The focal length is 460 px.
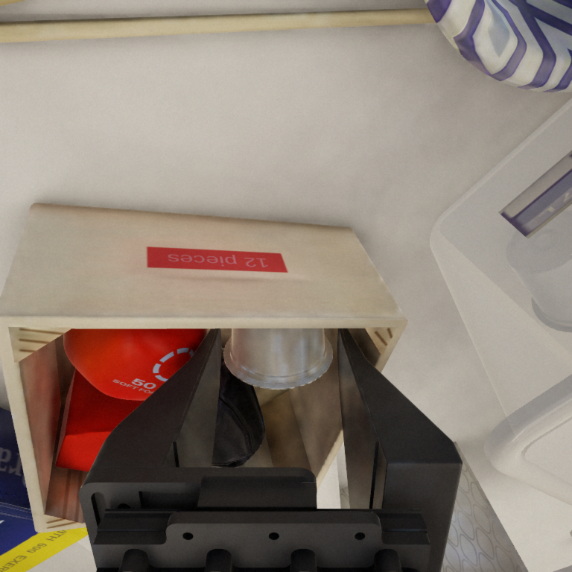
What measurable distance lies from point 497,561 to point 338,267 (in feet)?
0.870

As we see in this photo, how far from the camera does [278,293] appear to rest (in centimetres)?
16.1

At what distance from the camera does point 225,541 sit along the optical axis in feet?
0.356

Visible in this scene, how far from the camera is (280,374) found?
19.1cm

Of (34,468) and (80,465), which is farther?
(80,465)

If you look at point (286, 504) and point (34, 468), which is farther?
point (34, 468)

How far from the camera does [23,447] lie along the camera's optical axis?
16.4 cm

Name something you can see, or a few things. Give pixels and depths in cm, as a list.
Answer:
- chopstick (44, 30): 13.4 cm

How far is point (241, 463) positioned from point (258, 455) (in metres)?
0.026

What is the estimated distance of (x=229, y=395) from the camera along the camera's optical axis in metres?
0.220

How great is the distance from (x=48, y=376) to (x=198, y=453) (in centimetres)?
8.2

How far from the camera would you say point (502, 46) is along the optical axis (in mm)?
134

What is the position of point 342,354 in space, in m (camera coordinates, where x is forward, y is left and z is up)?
(0.181, -0.022, -0.027)

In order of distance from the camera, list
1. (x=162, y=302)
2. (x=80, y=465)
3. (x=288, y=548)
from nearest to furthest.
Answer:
1. (x=288, y=548)
2. (x=162, y=302)
3. (x=80, y=465)

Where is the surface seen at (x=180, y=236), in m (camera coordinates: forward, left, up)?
(0.174, 0.040, 0.019)

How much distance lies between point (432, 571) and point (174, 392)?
9.6 cm

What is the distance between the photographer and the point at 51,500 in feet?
0.662

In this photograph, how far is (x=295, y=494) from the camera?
0.376 feet
